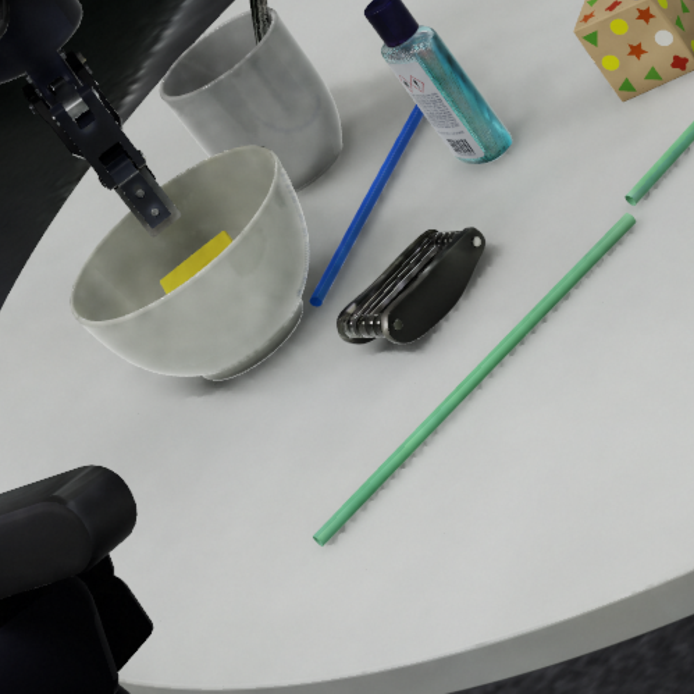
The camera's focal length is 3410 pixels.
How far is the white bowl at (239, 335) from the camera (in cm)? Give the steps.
Actual size: about 13.7 cm
Edge pixels: (114, 353), (298, 202)
Size in the image = sqrt((298 - 114)^2 + (353 - 202)^2) = 238 px
Distance from the camera = focal length * actual size / size in the image = 3410 * 13.7 / 238 = 196.3 cm
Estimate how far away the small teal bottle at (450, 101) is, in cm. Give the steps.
Actual size: about 9.0 cm
Edge pixels: (406, 40), (493, 160)
Size in the image = sqrt((493 - 406)^2 + (160 - 40)^2) = 148 px
Distance from the camera = focal length * actual size / size in the image = 3410 * 9.0 / 148 = 207.4 cm
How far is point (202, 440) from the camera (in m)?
1.947
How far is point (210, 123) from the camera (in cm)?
212.5
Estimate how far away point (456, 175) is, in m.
2.030
